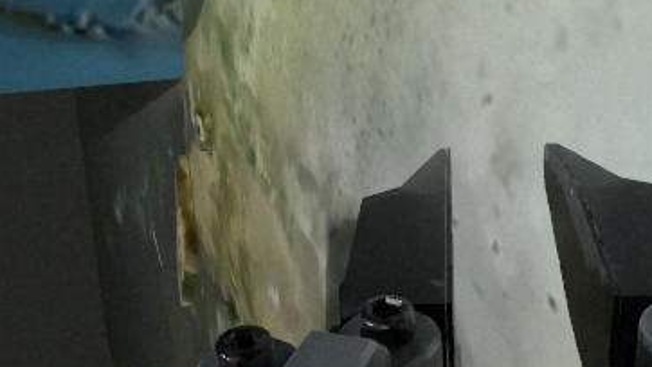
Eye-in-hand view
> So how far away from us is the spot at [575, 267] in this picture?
about 3.9 inches
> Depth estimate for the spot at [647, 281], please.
about 3.0 inches
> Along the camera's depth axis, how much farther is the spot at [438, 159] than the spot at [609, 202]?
about 1.2 inches
